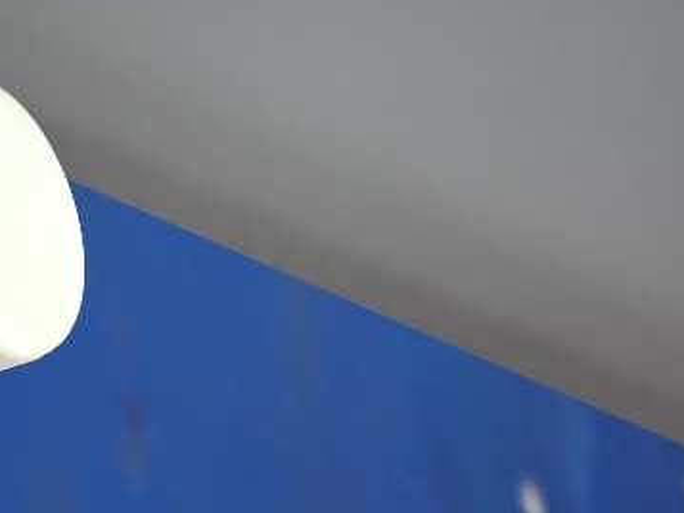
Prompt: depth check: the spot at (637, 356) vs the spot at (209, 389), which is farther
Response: The spot at (637, 356).

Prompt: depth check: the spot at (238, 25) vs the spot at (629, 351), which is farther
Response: The spot at (629, 351).

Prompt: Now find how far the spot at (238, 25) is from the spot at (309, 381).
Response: About 66 mm.

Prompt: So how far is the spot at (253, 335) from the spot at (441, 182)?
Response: About 108 mm.

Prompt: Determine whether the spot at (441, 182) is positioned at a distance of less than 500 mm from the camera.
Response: No.

